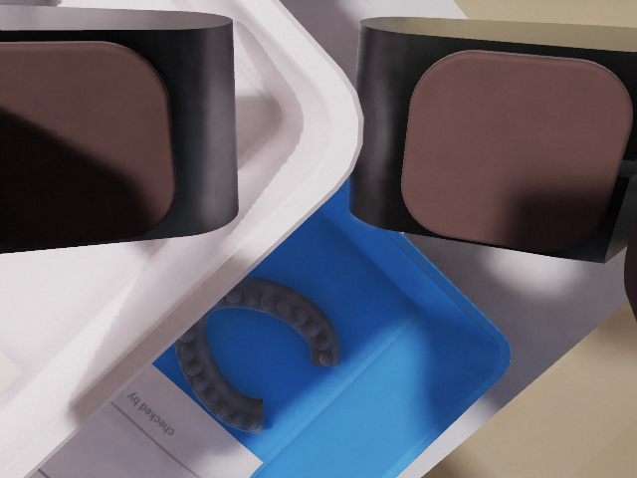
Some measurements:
- What's nearer the camera in this picture, the surface at 403,305 or the surface at 267,99?
= surface at 267,99
- Which one is farther, camera-wise: the surface at 438,178 or the dental model at pixel 198,374?
= dental model at pixel 198,374
- how about the surface at 219,476, is it farther than 5 inches from the camera
Yes or no?
= yes
- how much further back is the surface at 437,385 compared to the surface at 239,38
I need it in inches. Just the number.
= 5.2
